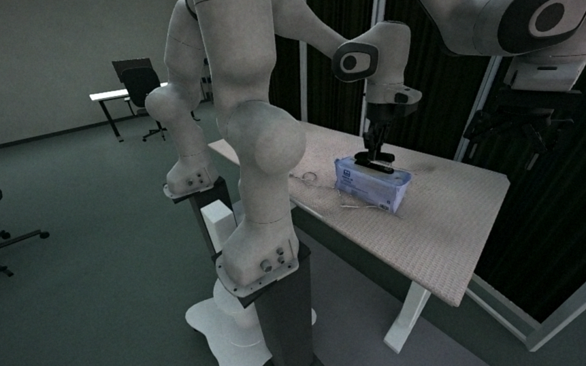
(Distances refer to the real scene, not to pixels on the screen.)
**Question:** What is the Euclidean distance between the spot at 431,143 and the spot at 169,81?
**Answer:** about 117.0 centimeters

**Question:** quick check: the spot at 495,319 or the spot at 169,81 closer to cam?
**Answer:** the spot at 169,81

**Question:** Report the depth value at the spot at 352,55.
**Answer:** about 50.4 centimeters

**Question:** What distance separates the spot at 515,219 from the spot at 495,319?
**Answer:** about 55.2 centimeters

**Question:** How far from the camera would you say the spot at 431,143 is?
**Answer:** about 107.3 centimeters

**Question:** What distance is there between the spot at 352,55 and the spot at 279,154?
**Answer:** about 36.5 centimeters

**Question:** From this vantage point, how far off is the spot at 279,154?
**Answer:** about 30.9 centimeters

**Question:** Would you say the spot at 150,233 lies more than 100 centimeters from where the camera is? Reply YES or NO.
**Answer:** YES

